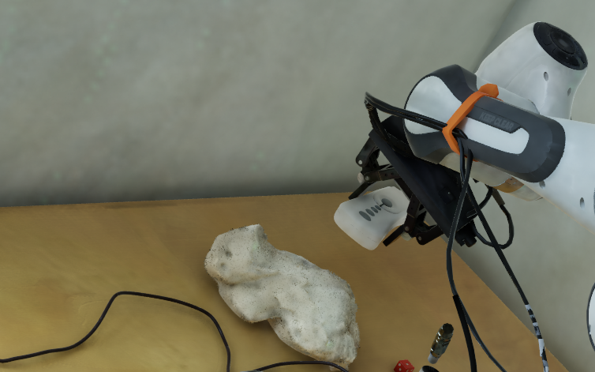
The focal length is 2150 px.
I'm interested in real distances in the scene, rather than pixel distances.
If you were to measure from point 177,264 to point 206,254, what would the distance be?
0.185 feet

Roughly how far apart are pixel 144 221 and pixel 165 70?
0.172 m

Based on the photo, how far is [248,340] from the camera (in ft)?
7.401

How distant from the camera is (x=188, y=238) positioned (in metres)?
2.366

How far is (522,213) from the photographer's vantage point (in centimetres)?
267.1

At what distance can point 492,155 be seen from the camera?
2029mm

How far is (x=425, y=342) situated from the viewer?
7.987ft

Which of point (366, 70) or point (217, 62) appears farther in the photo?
point (366, 70)

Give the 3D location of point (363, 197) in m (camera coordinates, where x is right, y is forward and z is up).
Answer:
(0.074, 2.420, -0.012)

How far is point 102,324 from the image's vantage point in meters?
2.149

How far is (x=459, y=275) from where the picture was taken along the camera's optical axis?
2.609m

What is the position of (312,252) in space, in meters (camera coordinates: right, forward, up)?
(0.018, 2.478, -0.076)

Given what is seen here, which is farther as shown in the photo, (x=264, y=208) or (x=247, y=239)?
(x=264, y=208)

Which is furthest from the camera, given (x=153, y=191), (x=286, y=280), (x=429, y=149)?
(x=153, y=191)

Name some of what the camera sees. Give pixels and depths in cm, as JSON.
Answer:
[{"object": "white plush animal", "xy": [244, 262], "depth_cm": 227.1}, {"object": "white remote control", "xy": [361, 225], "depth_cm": 238.1}]

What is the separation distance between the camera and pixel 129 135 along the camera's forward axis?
2335 millimetres

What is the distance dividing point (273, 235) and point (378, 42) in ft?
0.871

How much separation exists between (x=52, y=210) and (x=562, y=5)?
722 millimetres
